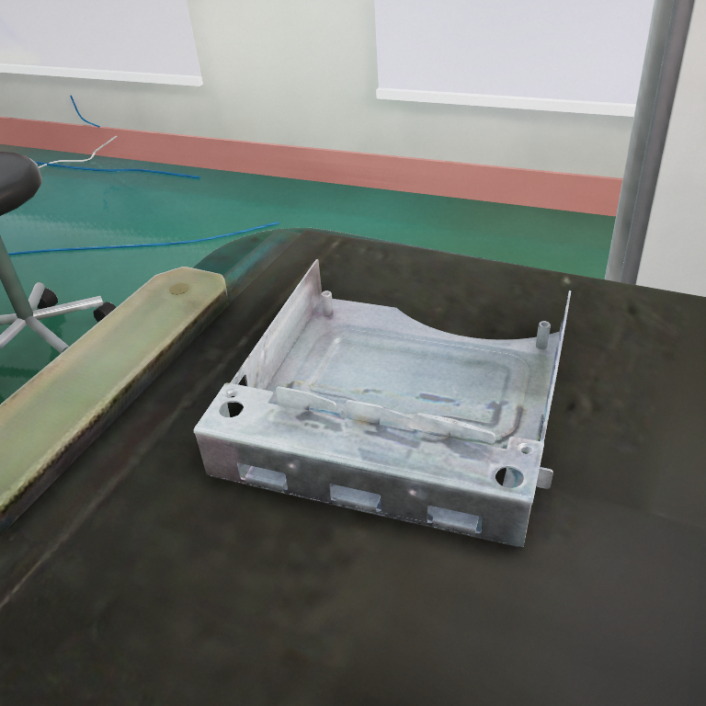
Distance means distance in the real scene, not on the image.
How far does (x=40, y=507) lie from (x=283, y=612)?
0.097 metres

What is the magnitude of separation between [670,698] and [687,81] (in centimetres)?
58.3

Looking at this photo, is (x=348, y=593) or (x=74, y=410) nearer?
(x=348, y=593)

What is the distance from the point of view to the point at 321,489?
22.9 cm

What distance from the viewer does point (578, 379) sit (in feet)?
0.898

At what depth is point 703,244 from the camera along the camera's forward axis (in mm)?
693

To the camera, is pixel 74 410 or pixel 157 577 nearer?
pixel 157 577

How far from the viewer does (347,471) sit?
0.718 ft

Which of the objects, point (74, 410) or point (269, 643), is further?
point (74, 410)

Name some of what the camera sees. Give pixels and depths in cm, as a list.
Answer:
- silver metal accessory (409, 395): 27.1 cm

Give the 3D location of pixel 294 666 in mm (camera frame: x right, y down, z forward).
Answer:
(-16, 84, 191)

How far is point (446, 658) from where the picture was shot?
0.190 metres

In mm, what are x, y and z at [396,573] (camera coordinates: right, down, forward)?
(13, 66, 211)

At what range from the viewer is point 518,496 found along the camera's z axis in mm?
201

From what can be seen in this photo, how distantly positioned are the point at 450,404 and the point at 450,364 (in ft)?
0.076

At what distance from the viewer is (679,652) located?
0.187 meters

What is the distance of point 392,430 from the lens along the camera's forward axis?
0.226 m

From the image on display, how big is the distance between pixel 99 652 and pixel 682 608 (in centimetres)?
16.3
